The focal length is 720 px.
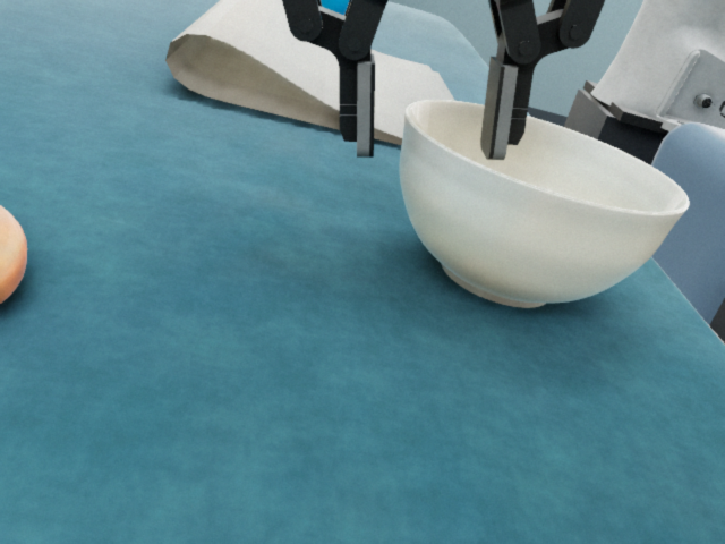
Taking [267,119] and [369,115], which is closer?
[369,115]

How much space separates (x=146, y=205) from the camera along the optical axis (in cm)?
29.4

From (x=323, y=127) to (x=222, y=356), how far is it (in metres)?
0.271

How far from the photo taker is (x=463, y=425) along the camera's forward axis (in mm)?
217

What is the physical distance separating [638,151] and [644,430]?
25.28 inches

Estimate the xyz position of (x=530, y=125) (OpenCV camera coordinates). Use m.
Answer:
(0.081, -0.070, 0.345)

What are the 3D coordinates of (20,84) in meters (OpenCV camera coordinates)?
(-0.182, -0.100, 0.384)

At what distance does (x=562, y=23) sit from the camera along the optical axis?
0.861 feet

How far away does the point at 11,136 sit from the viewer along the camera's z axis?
32.0 centimetres

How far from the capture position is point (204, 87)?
0.457 metres

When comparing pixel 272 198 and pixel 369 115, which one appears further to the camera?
pixel 272 198

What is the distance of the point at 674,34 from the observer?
77.6cm

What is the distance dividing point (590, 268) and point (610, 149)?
98mm

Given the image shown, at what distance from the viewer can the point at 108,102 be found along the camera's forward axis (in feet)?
1.294

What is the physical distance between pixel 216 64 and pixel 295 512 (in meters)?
0.416

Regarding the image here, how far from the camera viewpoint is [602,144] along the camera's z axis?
0.335 metres

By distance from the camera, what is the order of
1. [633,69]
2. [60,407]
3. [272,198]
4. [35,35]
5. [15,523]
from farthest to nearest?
1. [633,69]
2. [35,35]
3. [272,198]
4. [60,407]
5. [15,523]
